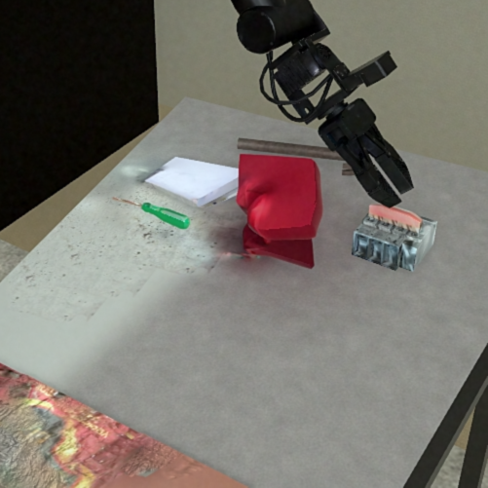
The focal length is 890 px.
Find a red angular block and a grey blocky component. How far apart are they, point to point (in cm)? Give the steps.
Red angular block: at (274, 204), depth ≈ 149.7 cm
Grey blocky component: at (387, 230), depth ≈ 143.9 cm
Gap across the image ≈ 18.1 cm
Depth gap = 149.7 - 143.9 = 5.8 cm
Total distance = sqrt(gap across the image^2 + depth gap^2) = sqrt(18.1^2 + 5.8^2) = 19.0 cm
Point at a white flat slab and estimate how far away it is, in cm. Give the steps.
Pixel: (176, 174)
Opposite edges: (150, 174), (230, 190)
Apparent size = sqrt((230 - 150)^2 + (190 - 174)^2) = 82 px
Actual size ≈ 15.7 cm
Distance from the camera = focal length * actual size / apparent size = 890 * 15.7 / 82 = 170.4 cm
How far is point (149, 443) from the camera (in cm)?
113.7
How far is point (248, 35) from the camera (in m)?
1.406
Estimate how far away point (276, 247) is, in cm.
145.2
